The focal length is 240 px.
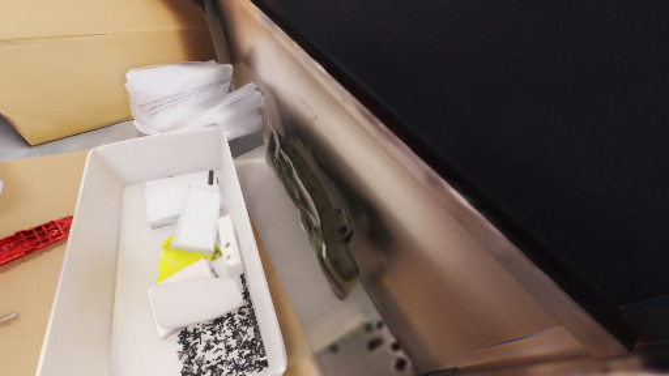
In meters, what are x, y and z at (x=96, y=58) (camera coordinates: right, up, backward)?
(-0.472, 0.257, -0.466)

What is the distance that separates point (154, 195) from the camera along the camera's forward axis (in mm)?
379

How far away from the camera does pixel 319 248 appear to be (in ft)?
0.998

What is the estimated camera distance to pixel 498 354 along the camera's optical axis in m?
0.213

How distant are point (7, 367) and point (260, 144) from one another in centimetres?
44.7

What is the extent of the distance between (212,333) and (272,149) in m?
0.284

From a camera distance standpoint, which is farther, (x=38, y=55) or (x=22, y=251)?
(x=38, y=55)

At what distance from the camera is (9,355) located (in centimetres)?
24.8

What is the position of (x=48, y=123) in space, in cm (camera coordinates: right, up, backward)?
(-52.1, 11.8, -43.0)

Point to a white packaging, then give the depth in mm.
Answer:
(143,94), 463 mm

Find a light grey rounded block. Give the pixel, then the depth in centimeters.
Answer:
(205,306), 28.2 centimeters

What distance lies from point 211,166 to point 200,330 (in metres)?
0.280

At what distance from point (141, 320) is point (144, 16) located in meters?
0.636

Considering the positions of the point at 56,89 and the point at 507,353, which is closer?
the point at 507,353

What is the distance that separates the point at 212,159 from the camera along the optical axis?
444 mm

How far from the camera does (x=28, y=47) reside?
0.405m

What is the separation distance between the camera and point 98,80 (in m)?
0.471

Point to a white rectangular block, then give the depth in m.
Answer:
(158, 200), 0.375 m

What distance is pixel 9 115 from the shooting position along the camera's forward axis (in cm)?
39.8

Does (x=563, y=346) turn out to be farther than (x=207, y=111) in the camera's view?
No
